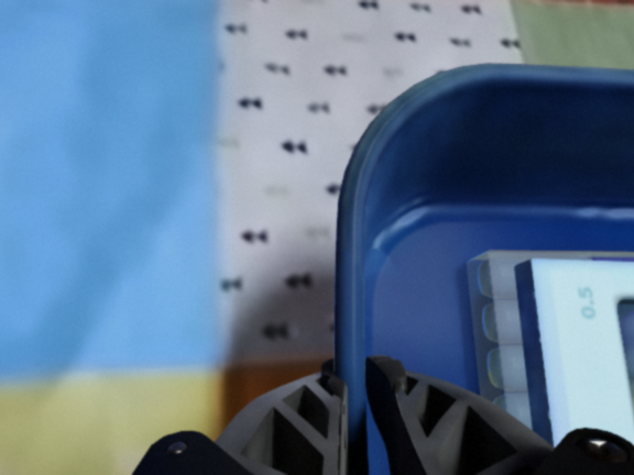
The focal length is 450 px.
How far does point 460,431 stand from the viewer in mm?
75

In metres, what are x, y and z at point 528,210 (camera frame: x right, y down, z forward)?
(0.083, -0.010, 0.174)

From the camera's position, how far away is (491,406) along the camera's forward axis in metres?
0.077

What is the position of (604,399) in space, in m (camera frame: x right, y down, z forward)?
(0.085, 0.048, 0.131)

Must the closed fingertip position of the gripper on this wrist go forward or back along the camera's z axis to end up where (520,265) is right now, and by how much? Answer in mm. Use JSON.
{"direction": "forward", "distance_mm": 27}

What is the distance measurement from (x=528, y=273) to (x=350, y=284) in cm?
7.3

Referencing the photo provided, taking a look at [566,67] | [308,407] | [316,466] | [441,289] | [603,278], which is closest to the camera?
[316,466]

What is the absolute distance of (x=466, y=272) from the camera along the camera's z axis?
0.166 metres

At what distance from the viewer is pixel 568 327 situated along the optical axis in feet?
0.446

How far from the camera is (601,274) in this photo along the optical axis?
0.142 meters

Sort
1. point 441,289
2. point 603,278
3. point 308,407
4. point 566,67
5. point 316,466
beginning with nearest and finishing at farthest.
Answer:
1. point 316,466
2. point 308,407
3. point 566,67
4. point 603,278
5. point 441,289

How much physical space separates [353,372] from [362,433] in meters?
0.012

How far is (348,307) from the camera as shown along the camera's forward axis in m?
0.097

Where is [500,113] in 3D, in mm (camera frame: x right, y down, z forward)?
(53, -36, 130)

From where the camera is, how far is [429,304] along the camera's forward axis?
16.1 centimetres

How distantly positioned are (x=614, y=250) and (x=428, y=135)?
0.335ft

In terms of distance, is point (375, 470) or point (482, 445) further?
point (375, 470)

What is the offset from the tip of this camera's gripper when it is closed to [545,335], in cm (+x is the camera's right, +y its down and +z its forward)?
(5.7, -0.9, 1.5)

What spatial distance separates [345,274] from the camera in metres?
0.100

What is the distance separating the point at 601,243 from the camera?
0.575 feet

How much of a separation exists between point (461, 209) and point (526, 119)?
0.046 m

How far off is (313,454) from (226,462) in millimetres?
19

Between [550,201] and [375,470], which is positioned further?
[550,201]

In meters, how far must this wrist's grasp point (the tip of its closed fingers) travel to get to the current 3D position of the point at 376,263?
0.054

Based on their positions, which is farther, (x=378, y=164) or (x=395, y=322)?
(x=395, y=322)

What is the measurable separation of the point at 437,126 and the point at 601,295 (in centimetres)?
7.5

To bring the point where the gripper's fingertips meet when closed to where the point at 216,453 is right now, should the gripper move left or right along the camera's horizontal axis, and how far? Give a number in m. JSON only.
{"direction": "left", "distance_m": 0.024}
